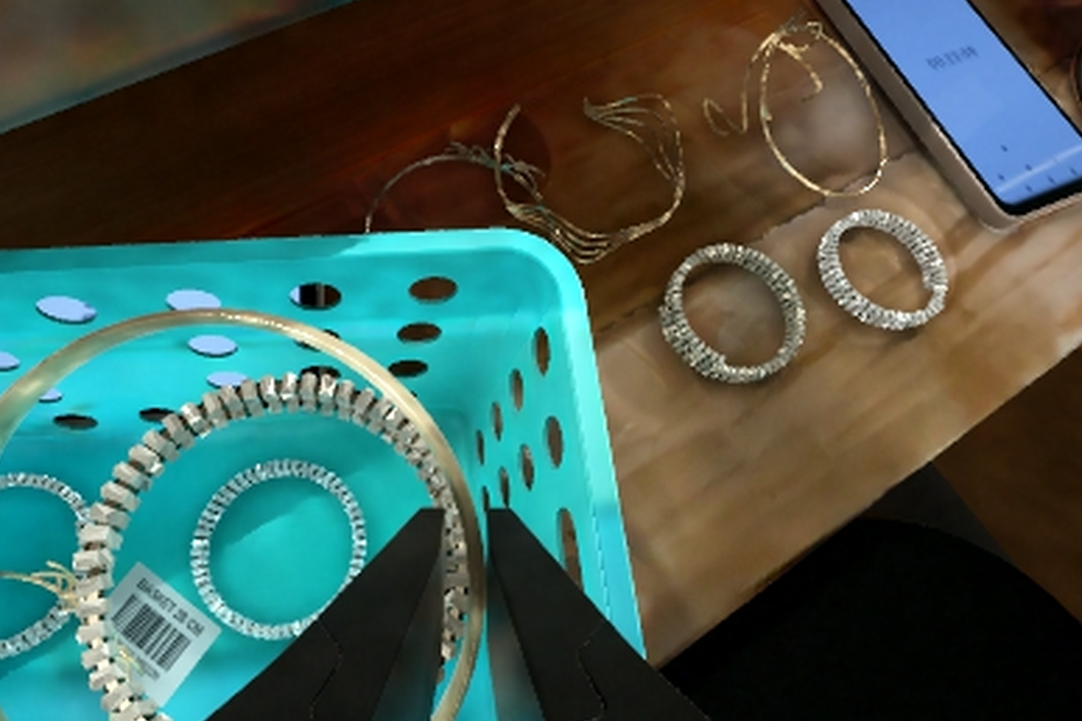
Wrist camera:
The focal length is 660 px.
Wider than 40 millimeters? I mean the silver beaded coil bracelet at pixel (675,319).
Yes.
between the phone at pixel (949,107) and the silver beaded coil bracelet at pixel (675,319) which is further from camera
The phone.
